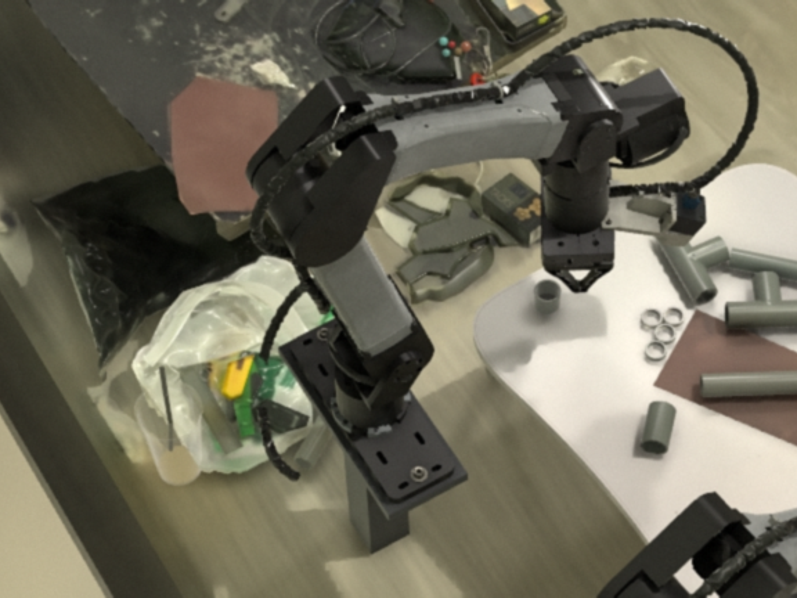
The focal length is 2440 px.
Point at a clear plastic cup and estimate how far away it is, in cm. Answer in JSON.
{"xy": [166, 404], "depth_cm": 239.8}
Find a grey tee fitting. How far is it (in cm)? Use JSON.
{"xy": [735, 319], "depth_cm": 230.4}
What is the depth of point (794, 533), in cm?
176.5
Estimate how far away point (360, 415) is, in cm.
223.2
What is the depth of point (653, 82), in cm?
209.5
